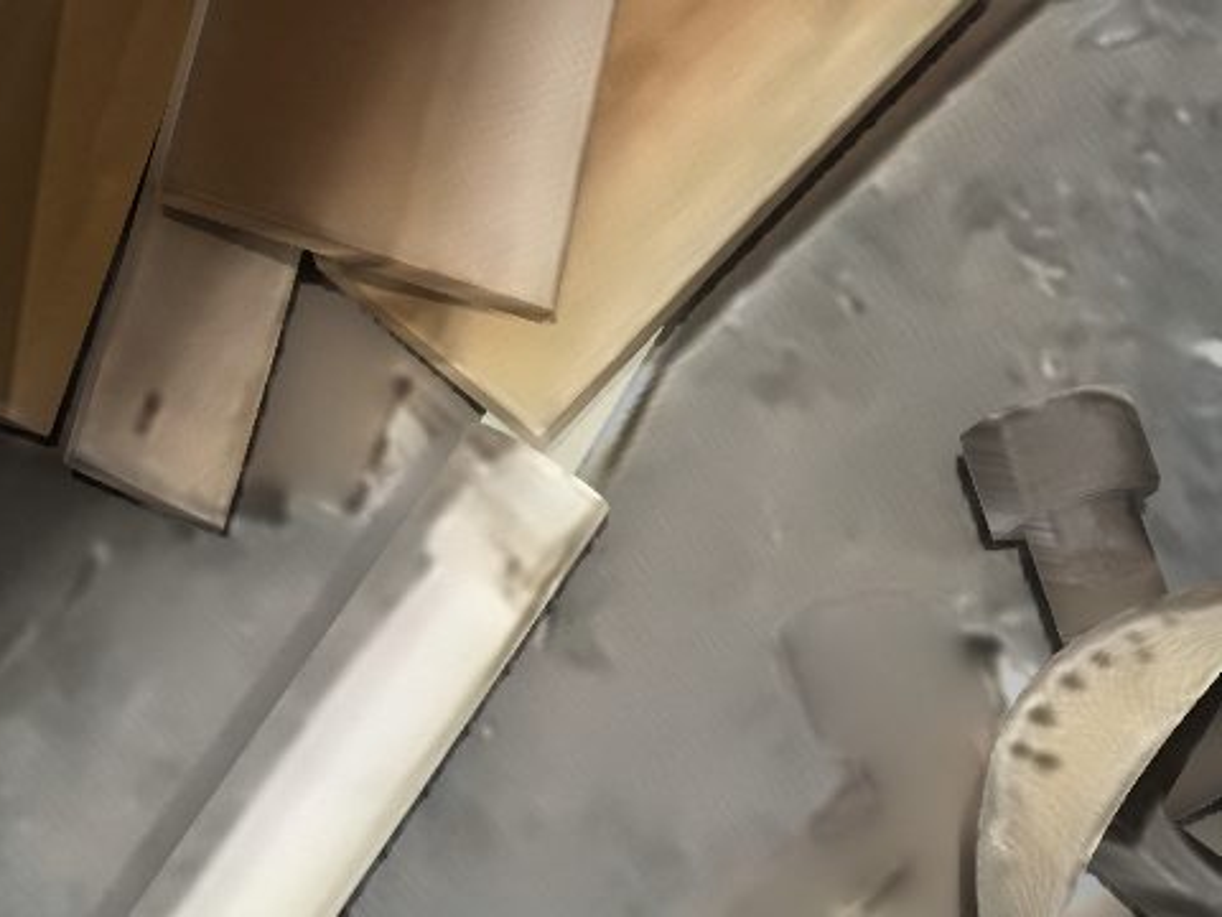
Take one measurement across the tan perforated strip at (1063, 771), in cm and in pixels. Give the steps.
Real size ≈ 6.5 cm
Edge pixels: (977, 906), (1178, 591)
Size in pixels = √((1178 - 977)² + (906 - 591)²) = 374 px
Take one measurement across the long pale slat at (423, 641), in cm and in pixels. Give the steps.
Real size ≈ 3.0 cm
Edge pixels: (354, 593), (488, 687)
Size in pixels = √((488 - 354)² + (687 - 593)²) = 164 px
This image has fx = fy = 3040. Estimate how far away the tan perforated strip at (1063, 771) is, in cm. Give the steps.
Distance from the camera = focal length × real size / size in pixels = 3040 × 6.5 / 374 = 52.8 cm
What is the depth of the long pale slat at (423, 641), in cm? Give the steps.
Distance from the camera = focal length × real size / size in pixels = 3040 × 3.0 / 164 = 55.6 cm
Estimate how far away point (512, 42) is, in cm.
58.5
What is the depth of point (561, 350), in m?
0.57
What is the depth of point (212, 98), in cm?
56.6
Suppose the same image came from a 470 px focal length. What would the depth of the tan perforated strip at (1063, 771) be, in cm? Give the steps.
Distance from the camera = focal length × real size / size in pixels = 470 × 6.5 / 374 = 8.2 cm
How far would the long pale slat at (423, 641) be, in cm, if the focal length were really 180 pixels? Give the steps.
Distance from the camera = focal length × real size / size in pixels = 180 × 3.0 / 164 = 3.3 cm
